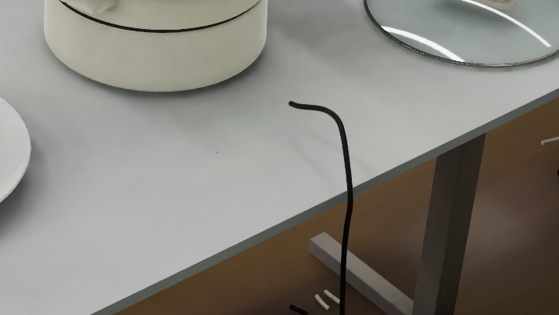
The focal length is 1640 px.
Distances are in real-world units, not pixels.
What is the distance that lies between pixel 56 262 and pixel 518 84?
658 mm

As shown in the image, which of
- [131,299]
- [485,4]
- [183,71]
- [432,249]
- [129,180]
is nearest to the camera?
[131,299]

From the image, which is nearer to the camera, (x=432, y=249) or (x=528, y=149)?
(x=432, y=249)

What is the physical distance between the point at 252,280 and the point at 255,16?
0.931 m

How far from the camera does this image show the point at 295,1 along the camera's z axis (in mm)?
2166

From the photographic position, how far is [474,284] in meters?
2.872

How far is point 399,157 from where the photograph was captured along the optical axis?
1.904m

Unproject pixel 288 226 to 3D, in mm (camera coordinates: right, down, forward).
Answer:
(9, 76, 1806)

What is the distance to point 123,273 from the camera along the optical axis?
5.599ft

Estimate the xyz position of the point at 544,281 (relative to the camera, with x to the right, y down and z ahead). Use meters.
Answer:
(0.464, 0.217, 2.893)

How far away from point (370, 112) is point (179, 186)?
0.276 metres

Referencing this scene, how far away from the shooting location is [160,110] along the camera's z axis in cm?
194.5

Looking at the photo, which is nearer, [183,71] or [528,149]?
[183,71]

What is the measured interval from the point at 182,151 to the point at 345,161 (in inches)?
7.62

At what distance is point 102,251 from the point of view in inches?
68.16

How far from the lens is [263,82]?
2009mm

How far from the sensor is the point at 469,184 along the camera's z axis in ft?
8.340
